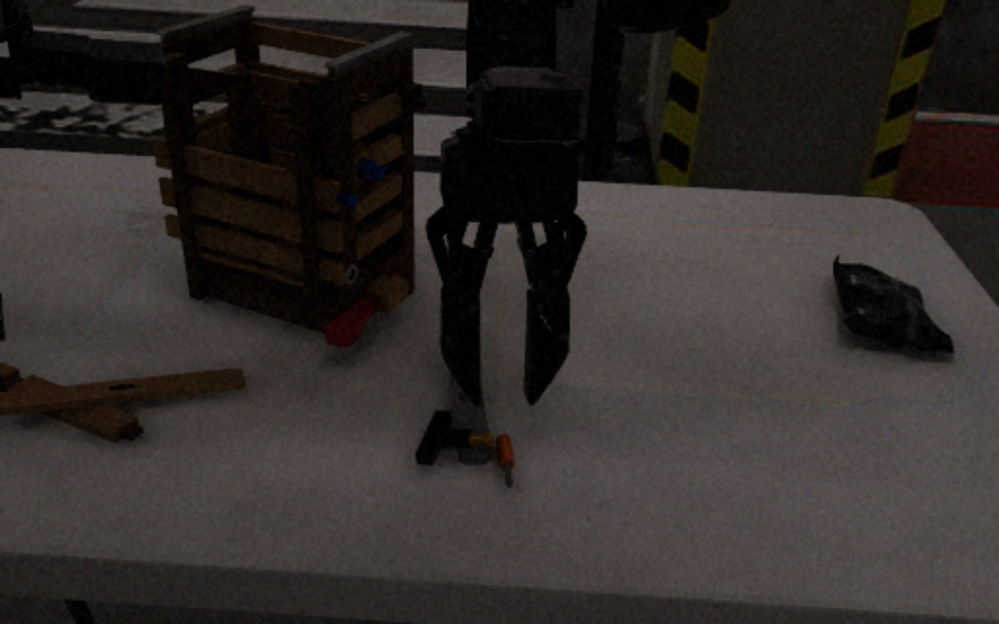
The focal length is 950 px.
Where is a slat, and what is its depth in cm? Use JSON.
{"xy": [110, 418], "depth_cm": 63.9}
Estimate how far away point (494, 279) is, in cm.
84.8
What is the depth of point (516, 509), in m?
0.591
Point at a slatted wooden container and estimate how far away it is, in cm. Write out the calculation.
Position in the image: (303, 236)
Endpoints: (241, 268), (279, 76)
Size in pixels = √((279 - 241)² + (268 - 76)²) = 196 px
Actual size ≈ 15.5 cm
Depth = focal length × actual size / size in pixels = 950 × 15.5 / 196 = 75.1 cm
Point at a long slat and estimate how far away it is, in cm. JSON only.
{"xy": [6, 398], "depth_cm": 63.7}
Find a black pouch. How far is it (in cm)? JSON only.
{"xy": [877, 314], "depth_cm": 77.0}
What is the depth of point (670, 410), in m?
0.688
